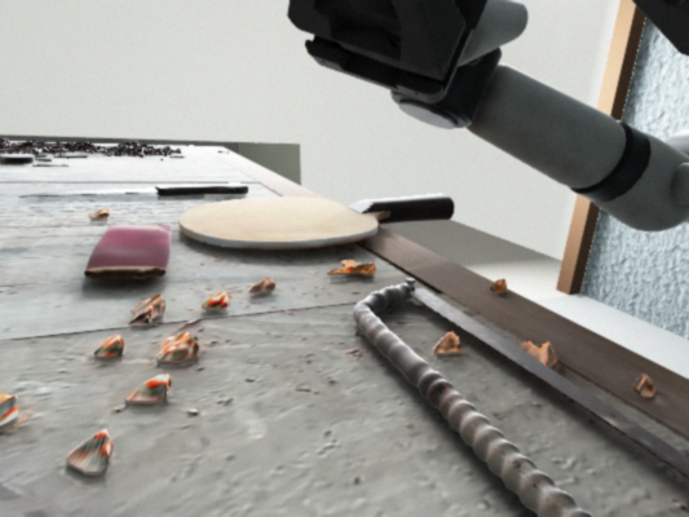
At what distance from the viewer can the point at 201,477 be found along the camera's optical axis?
0.466ft

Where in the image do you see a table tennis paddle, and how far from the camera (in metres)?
(230, 219), 0.403 metres

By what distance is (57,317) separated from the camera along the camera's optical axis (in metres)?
0.234

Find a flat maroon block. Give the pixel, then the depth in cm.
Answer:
(114,247), 30.6 cm

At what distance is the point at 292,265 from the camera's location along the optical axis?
337mm

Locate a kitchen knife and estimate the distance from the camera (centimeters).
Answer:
[238, 188], 54.1 centimeters

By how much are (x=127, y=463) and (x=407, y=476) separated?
0.276ft

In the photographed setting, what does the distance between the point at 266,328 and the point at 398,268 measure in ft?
0.450

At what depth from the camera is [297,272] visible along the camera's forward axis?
326mm

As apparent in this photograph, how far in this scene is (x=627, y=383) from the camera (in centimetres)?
21.8

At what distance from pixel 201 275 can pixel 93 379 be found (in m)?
0.125

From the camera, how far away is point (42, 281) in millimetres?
275

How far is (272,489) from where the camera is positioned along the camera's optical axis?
141 millimetres

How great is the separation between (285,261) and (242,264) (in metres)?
0.030

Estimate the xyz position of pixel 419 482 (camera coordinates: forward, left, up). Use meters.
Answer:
(0.149, -0.022, -0.067)

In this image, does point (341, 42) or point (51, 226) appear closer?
point (341, 42)

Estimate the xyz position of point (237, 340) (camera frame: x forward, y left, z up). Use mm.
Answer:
(224, 49, -37)

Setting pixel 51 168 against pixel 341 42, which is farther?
pixel 51 168

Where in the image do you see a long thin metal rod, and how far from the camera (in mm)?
(506, 460), 147 mm

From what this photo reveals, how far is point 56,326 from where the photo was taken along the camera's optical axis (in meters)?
0.226

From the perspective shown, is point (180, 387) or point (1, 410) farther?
point (180, 387)
